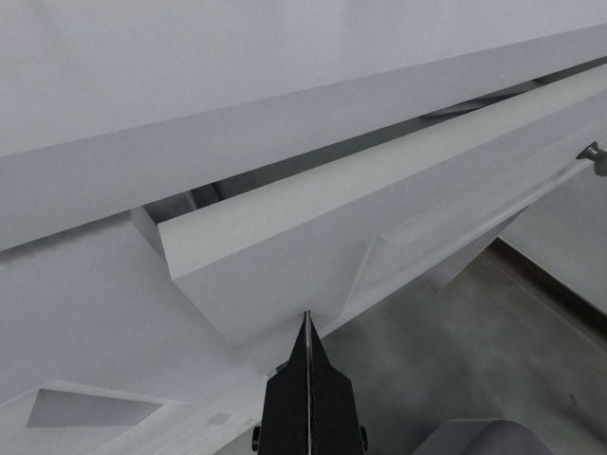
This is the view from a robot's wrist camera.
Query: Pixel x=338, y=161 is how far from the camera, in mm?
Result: It's 69mm away.
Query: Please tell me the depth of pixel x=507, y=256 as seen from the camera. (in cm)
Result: It's roughly 85.3cm from the lens.
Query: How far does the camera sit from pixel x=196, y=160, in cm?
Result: Looks like 4.7cm.
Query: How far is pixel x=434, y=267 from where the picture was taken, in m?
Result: 0.783m from the camera.
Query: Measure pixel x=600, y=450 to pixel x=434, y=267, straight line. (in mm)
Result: The distance is about 543mm.
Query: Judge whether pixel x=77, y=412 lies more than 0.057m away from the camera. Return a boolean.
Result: true
